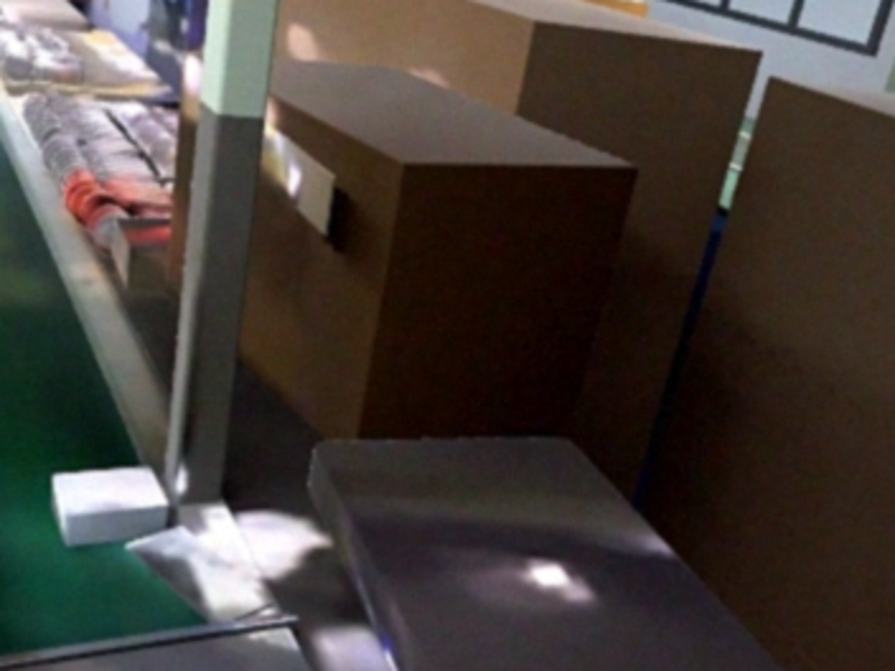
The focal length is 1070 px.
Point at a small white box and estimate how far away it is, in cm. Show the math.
Location: (92, 499)
Edges: (53, 511), (167, 498)
Span in pixels = √((167 − 53)² + (511 − 498)²) = 115 px
True span ≈ 10.4 cm
Depth = focal length × true span / span in pixels = 1070 × 10.4 / 115 = 96.8 cm
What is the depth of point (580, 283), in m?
1.311
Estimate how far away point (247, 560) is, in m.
1.021
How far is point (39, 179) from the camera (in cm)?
197.7
